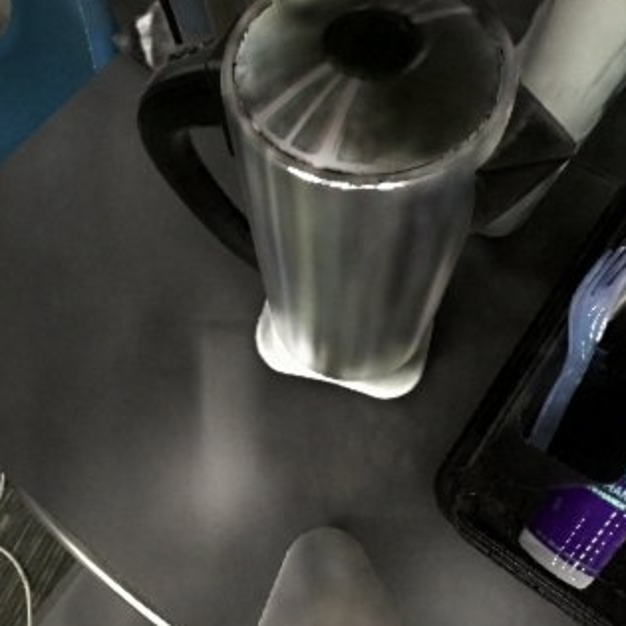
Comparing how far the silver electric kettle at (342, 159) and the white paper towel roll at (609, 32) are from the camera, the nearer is the silver electric kettle.
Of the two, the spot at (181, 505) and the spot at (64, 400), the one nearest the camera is the spot at (181, 505).
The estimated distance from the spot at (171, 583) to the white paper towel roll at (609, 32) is 0.492 m.
